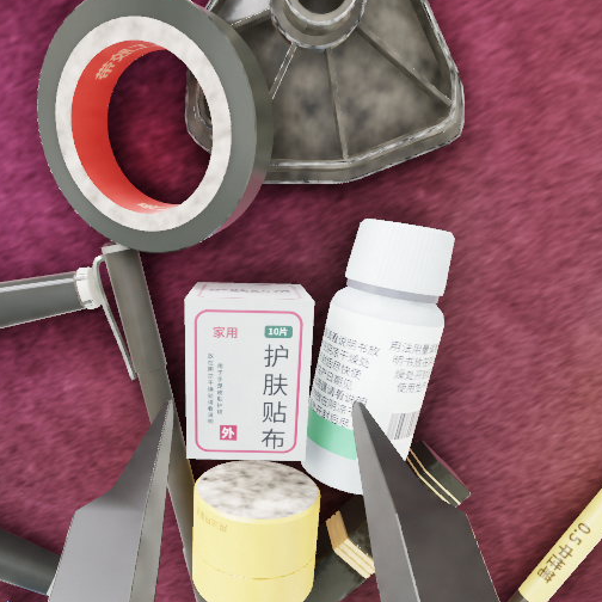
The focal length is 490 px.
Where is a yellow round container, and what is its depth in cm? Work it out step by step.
Location: (257, 524)
Opposite edges: (193, 518), (318, 518)
Size in pixels = 318 - 193 = 125 px
True size ~ 3.8 cm
Distance = focal length * true size / size in pixels = 490 * 3.8 / 125 = 14.9 cm
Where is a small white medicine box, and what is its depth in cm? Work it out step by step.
Location: (237, 392)
Opposite edges: (246, 459), (250, 283)
Size in pixels = sqrt((250 - 246)**2 + (459 - 283)**2) = 176 px
True size ~ 5.2 cm
Distance = focal length * true size / size in pixels = 490 * 5.2 / 176 = 14.5 cm
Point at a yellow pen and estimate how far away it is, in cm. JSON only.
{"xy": [575, 536], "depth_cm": 17.7}
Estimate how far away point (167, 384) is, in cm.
16.2
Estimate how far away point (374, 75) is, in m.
0.13
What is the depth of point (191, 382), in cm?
13.2
